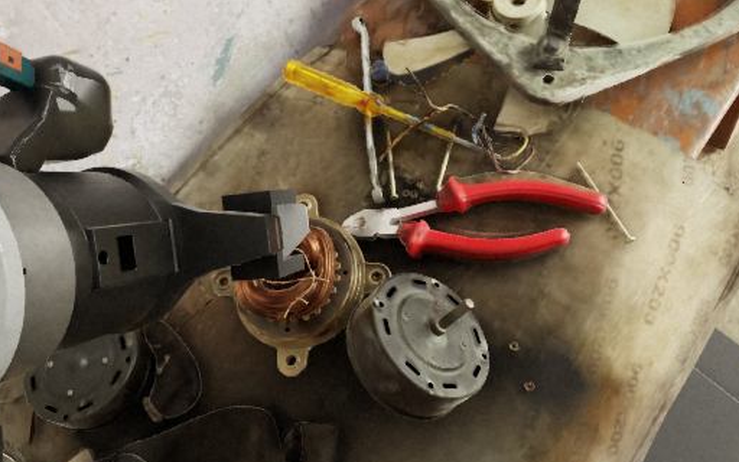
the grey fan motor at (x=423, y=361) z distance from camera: 346mm
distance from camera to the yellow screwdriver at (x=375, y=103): 475mm
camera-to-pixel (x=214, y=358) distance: 451mm
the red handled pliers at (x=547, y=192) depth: 419mm
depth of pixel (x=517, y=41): 456mm
